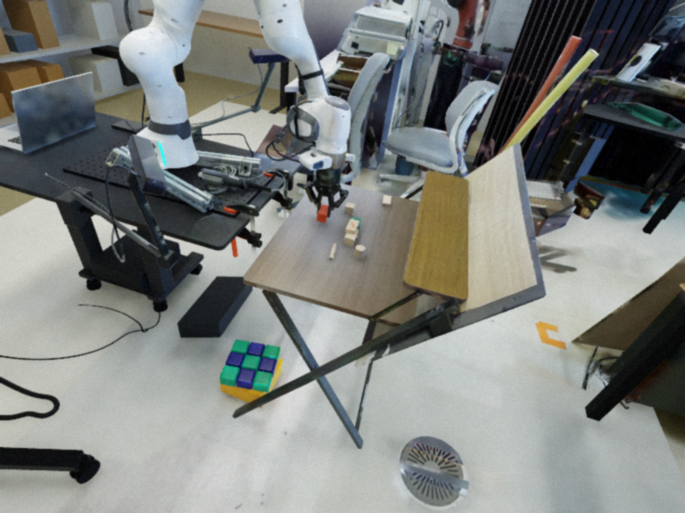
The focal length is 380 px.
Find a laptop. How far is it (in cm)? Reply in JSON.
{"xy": [45, 111], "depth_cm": 127.5}
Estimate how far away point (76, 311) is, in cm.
168.9
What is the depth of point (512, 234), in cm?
88.7
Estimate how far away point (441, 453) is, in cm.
138.7
